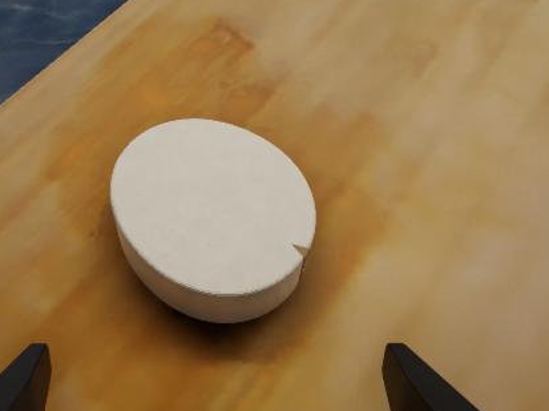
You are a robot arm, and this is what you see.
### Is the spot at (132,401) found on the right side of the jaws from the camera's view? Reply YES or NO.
NO

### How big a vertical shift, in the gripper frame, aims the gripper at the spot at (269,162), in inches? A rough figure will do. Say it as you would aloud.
one inch up

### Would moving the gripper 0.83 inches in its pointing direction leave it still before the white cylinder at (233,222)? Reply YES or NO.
YES

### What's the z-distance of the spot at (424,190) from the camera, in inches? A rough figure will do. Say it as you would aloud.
eight inches

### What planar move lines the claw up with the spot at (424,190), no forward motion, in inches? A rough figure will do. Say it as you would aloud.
three inches to the right / zero inches up

